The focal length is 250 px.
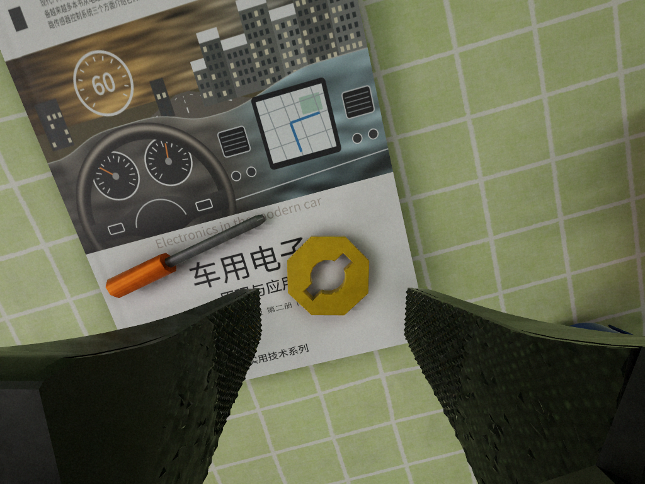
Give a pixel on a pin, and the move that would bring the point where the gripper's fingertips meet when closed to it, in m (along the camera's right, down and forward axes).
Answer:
(141, 278), offset (-0.103, -0.008, 0.037)

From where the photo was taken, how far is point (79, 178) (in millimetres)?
139

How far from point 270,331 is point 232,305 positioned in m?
0.088

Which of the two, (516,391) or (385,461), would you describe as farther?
(385,461)

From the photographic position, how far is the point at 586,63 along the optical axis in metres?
0.150

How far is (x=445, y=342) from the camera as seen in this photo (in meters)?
0.071

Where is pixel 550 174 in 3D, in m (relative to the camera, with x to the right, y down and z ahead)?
(0.147, -0.043, 0.159)

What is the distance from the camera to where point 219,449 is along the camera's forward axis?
0.187m

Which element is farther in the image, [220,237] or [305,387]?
[305,387]

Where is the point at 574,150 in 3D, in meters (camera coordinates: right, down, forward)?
(0.160, -0.058, 0.157)

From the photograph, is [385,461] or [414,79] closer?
[414,79]

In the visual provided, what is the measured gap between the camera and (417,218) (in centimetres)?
16.2

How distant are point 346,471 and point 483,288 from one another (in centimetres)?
17.4

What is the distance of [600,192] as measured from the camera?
16.1 centimetres

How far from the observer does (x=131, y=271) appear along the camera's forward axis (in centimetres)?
13.5

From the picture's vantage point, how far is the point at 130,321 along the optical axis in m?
0.152

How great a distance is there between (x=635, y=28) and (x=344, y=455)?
339mm

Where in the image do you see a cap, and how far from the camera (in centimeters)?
(346,293), 14.1 centimeters

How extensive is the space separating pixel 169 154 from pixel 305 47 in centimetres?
9.2
